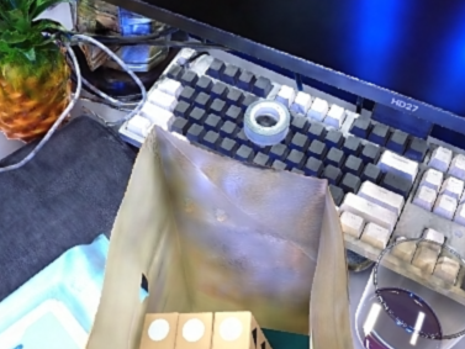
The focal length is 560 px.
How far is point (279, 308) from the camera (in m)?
0.366
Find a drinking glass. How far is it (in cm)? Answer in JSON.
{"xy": [419, 324], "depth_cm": 47.4}
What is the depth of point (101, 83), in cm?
64.7
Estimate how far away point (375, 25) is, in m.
0.385
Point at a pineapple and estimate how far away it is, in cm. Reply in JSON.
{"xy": [4, 75], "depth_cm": 53.2}
